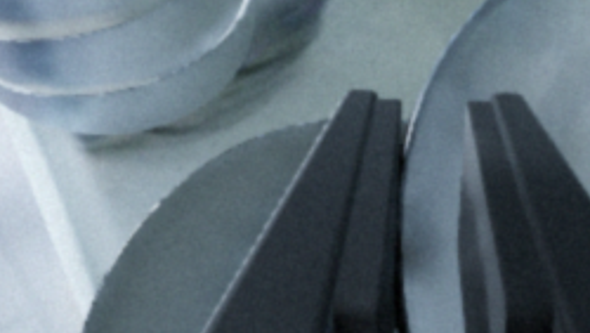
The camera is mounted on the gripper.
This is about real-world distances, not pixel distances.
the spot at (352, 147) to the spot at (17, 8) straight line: 15 centimetres.
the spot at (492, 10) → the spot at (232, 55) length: 17 centimetres.
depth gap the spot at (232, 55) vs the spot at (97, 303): 12 centimetres.
